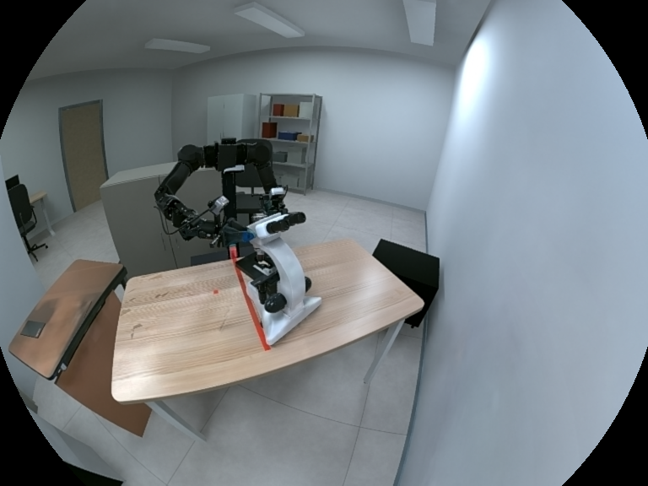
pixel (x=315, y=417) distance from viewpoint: 1.068 meters
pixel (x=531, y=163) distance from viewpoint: 0.613 meters
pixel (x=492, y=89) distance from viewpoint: 1.067 meters
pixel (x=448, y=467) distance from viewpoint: 0.462 meters
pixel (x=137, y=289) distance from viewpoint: 0.757 meters
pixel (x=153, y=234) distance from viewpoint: 1.315 meters
